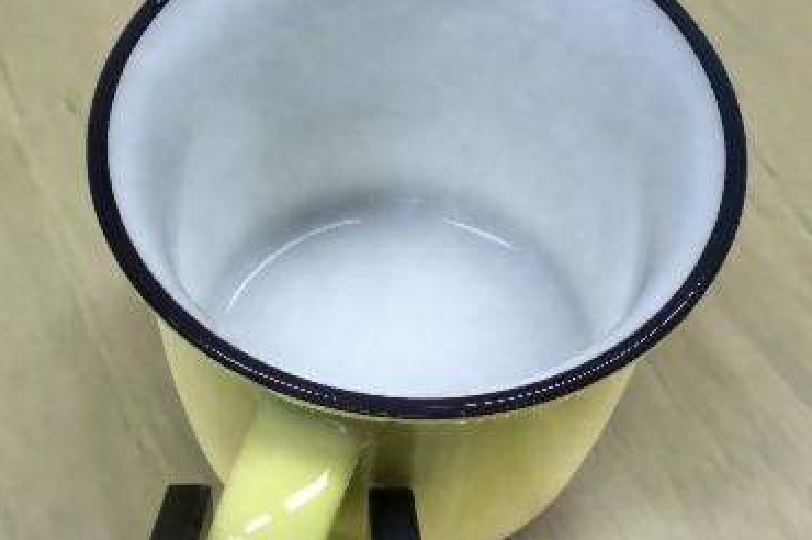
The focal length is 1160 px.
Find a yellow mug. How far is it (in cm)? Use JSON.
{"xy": [389, 301], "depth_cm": 24.3}
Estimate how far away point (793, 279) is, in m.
0.26
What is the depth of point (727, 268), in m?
0.26
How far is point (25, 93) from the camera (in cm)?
28.3
